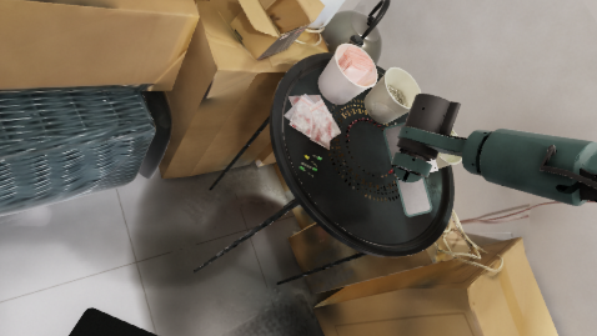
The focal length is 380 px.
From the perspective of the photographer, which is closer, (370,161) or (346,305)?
(370,161)

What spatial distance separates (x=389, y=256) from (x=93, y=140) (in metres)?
0.723

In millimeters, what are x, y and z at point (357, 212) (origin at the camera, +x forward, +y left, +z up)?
(734, -119, -89)

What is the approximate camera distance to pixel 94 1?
727mm

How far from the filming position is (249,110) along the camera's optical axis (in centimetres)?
109.0

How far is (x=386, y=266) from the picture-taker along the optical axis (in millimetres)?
1111

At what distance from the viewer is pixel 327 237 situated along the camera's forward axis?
4.317ft

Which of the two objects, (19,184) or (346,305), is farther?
(346,305)

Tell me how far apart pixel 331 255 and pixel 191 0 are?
89.6cm

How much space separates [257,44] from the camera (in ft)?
2.920

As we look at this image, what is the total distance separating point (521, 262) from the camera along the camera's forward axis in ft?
3.320

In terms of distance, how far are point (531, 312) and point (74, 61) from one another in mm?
1281

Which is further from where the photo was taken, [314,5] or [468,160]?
[314,5]

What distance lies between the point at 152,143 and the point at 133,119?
15.3 centimetres

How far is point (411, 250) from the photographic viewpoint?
74.7cm

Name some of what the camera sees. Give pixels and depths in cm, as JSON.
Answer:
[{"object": "small open cardboard box", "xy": [267, 10], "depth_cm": 97.3}, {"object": "large cardboard box", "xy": [91, 14], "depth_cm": 73.7}]

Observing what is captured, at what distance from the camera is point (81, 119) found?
92.3cm

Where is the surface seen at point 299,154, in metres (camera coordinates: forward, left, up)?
(0.722, -0.004, 0.025)
